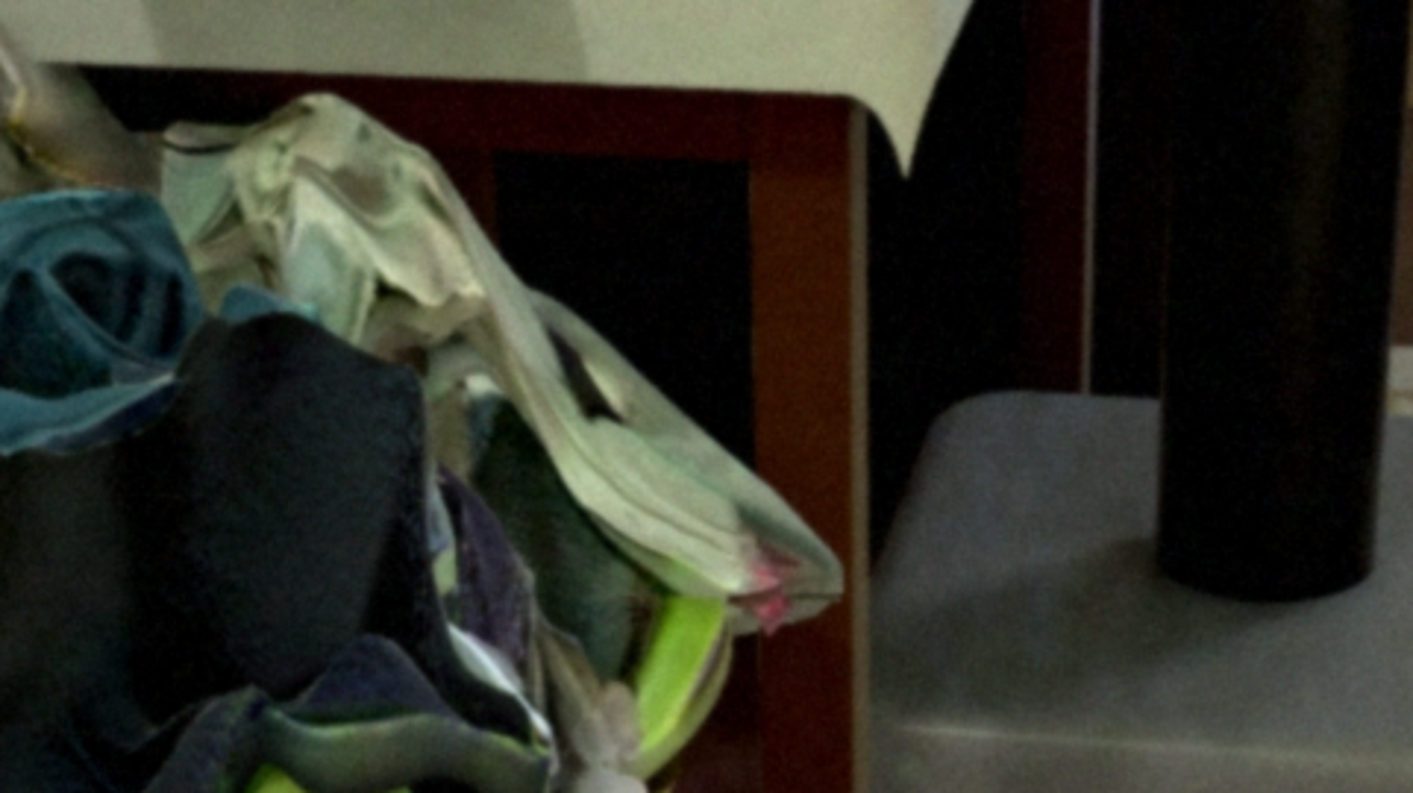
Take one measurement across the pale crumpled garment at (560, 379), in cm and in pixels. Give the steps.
Real size ≈ 34.7 cm
Opposite edges: (179, 121), (842, 571)
Size in pixels = √((842 - 179)² + (571 - 121)²) = 801 px
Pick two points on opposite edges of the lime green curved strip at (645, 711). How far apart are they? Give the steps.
Real size ≈ 3.5 cm
Opposite edges: (617, 689), (686, 742)
Size in pixels = √((686 - 617)² + (742 - 689)²) = 87 px
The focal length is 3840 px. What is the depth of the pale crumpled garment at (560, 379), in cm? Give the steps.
Depth = focal length × real size / size in pixels = 3840 × 34.7 / 801 = 166.4 cm
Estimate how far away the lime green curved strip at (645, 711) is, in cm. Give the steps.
Depth = focal length × real size / size in pixels = 3840 × 3.5 / 87 = 154.5 cm
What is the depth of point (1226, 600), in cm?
220.7
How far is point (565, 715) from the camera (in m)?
1.48
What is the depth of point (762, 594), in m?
1.55
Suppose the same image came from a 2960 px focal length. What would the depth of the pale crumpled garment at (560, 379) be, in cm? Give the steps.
Depth = focal length × real size / size in pixels = 2960 × 34.7 / 801 = 128.2 cm
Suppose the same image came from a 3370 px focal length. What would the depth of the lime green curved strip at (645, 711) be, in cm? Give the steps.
Depth = focal length × real size / size in pixels = 3370 × 3.5 / 87 = 135.6 cm
